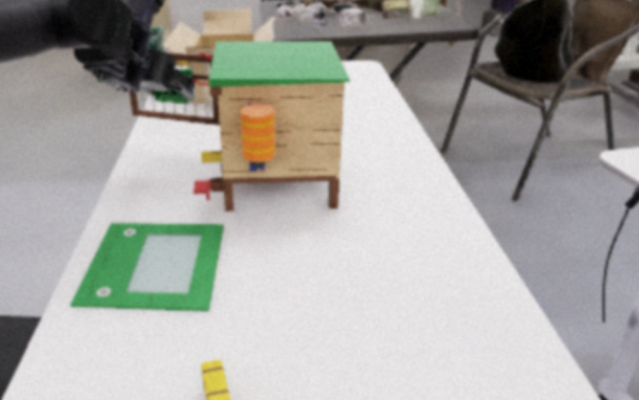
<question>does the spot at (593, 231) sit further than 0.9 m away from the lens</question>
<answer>Yes.</answer>
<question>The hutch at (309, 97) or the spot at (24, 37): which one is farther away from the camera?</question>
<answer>It would be the hutch at (309, 97).</answer>
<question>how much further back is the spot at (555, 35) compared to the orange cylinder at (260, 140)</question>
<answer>1.604 m behind.</answer>
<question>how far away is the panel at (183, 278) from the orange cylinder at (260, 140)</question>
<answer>The distance is about 0.208 m.</answer>
